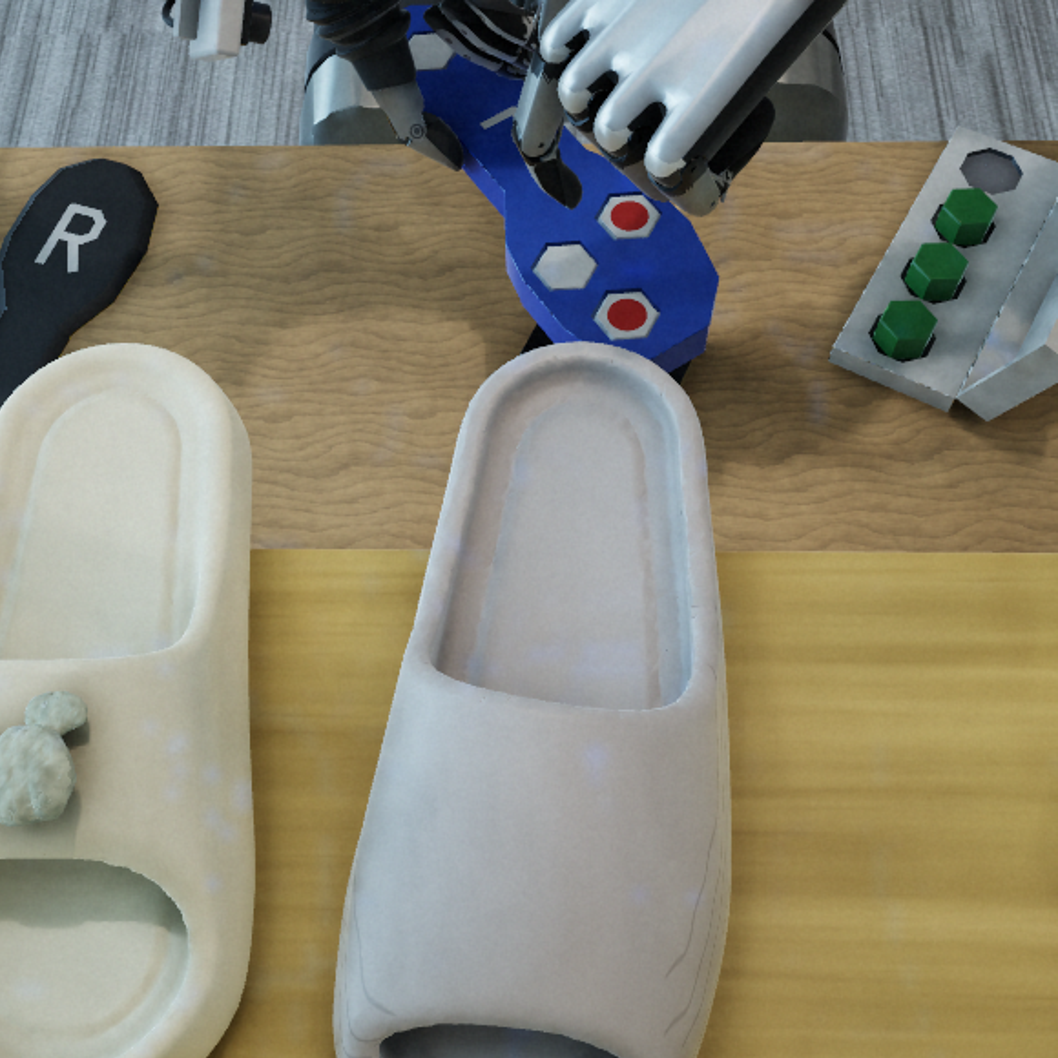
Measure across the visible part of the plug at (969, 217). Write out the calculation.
Actual size ≈ 2.2 cm
Opposite edges: (943, 204), (988, 227)
Size in pixels = √((988 − 943)² + (227 − 204)²) = 51 px
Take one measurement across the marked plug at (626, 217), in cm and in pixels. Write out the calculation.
Actual size ≈ 2.4 cm
Opposite edges: (598, 219), (659, 215)
Size in pixels = √((659 − 598)² + (219 − 215)²) = 61 px
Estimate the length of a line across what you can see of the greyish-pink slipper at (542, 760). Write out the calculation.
Actual size ≈ 9.9 cm
Opposite edges: (385, 734), (729, 791)
Size in pixels = √((729 − 385)² + (791 − 734)²) = 349 px
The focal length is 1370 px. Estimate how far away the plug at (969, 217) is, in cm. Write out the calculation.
Distance = focal length × actual size ÷ size in pixels = 1370 × 2.2 ÷ 51 = 59.1 cm
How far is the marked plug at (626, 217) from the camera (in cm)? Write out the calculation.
Distance = focal length × actual size ÷ size in pixels = 1370 × 2.4 ÷ 61 = 53.9 cm
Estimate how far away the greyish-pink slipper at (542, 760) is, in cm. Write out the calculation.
Distance = focal length × actual size ÷ size in pixels = 1370 × 9.9 ÷ 349 = 38.9 cm
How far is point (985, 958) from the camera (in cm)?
40.3
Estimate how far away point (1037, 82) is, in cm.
171.8
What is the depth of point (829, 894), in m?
0.413
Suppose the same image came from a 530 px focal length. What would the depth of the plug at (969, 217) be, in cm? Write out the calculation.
Distance = focal length × actual size ÷ size in pixels = 530 × 2.2 ÷ 51 = 22.9 cm
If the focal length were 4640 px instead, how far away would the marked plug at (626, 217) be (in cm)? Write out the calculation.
Distance = focal length × actual size ÷ size in pixels = 4640 × 2.4 ÷ 61 = 182.6 cm
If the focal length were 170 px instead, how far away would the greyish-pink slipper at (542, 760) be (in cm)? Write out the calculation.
Distance = focal length × actual size ÷ size in pixels = 170 × 9.9 ÷ 349 = 4.8 cm
